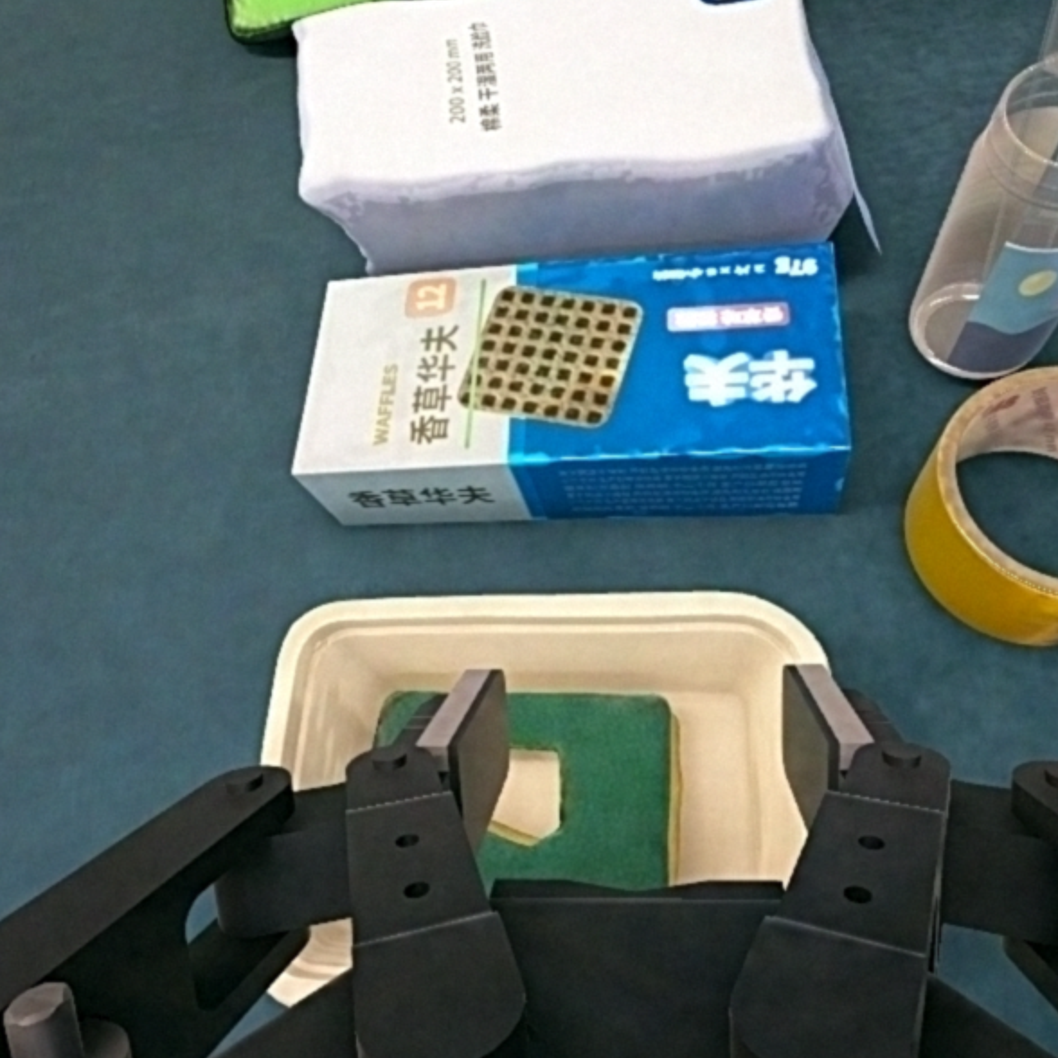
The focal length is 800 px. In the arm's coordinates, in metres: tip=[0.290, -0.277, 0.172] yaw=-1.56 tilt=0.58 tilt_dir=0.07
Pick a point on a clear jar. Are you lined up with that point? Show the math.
Clear jar: pixel (981, 312)
Going straight down, the gripper lands at: (665, 785)
Offset right in the picture ≈ 0.126 m
Offset up in the picture ≈ 0.170 m
Picture right, in the arm's axes = (cos(yaw), sin(yaw)) = (cos(-1.56), sin(-1.56)) = (0.011, -1.000)
Picture up, in the arm's axes = (-sin(yaw), cos(yaw)) = (1.000, 0.011)
Move = offset right · picture right + offset up · picture up = 0.126 · (0.011, -1.000) + 0.170 · (1.000, 0.011) = (0.171, -0.124) m
Goal = tip + move = (0.290, -0.277) + (0.171, -0.124) = (0.461, -0.401) m
Length of the move = √(0.171² + (-0.124)²) = 0.211 m
Lined up (within 0.02 m)? 0.211 ≥ 0.02, so no
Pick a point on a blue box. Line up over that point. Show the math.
Blue box: pixel (574, 376)
Going straight down, the gripper lands at: (665, 785)
Offset right in the picture ≈ -0.029 m
Offset up in the picture ≈ 0.150 m
Picture right, in the arm's axes = (cos(yaw), sin(yaw)) = (cos(-1.56), sin(-1.56)) = (0.011, -1.000)
Picture up, in the arm's axes = (-sin(yaw), cos(yaw)) = (1.000, 0.011)
Move = offset right · picture right + offset up · picture up = -0.029 · (0.011, -1.000) + 0.150 · (1.000, 0.011) = (0.150, 0.031) m
Goal = tip + move = (0.290, -0.277) + (0.150, 0.031) = (0.440, -0.246) m
Length of the move = √(0.150² + 0.031²) = 0.153 m
Lined up before moving (within 0.02 m)? 0.153 ≥ 0.02, so no
